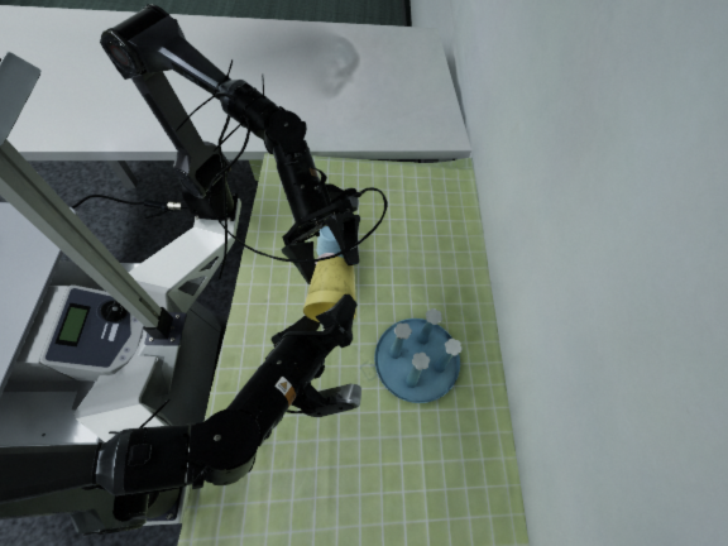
nearest pick (the spot at (190, 372), the blue cup stand located at (432, 370)) ... the blue cup stand located at (432, 370)
the spot at (485, 379) vs the spot at (436, 140) nearer camera ... the spot at (485, 379)
deeper object, the spot at (451, 18) vs the spot at (600, 46) ... the spot at (451, 18)
